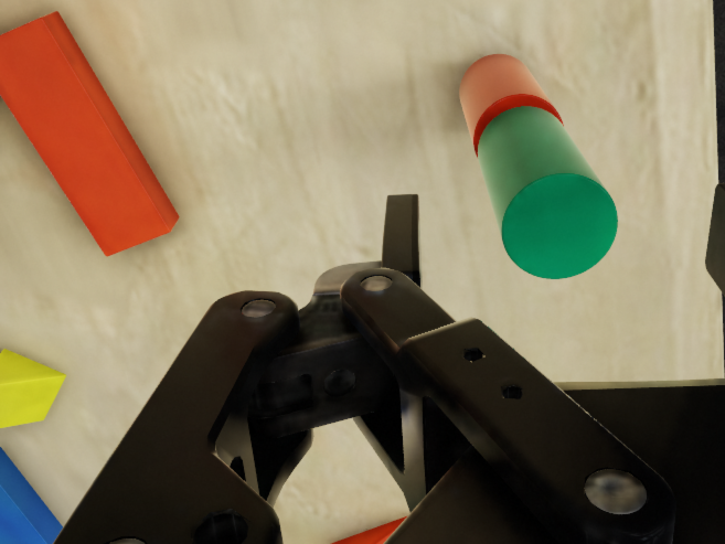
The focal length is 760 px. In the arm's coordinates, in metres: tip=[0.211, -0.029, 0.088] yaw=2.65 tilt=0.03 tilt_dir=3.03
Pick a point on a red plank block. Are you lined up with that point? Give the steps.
Red plank block: pixel (83, 121)
Spot straight below the gripper: (549, 195)
Error right in the picture ~ -0.154 m
Error up in the picture ~ -0.007 m, after correcting for the viewing angle (in raw pixels, the point is above the landing spot)
Picture right, in the arm's axes = (cos(yaw), sin(yaw)) = (cos(2.65), sin(2.65)) = (-0.882, 0.472)
Picture up, in the arm's axes = (-sin(yaw), cos(yaw)) = (-0.472, -0.882)
Move = error right * picture right + error up * picture up = -0.154 * (-0.882, 0.472) + (-0.007) * (-0.472, -0.882) = (0.139, -0.067) m
Goal = tip + move = (0.211, -0.029) + (0.139, -0.067) = (0.350, -0.096) m
Length of the move = sqrt(0.139**2 + (-0.067)**2) = 0.154 m
Lined up (within 0.02 m)? 0.154 >= 0.02, so no
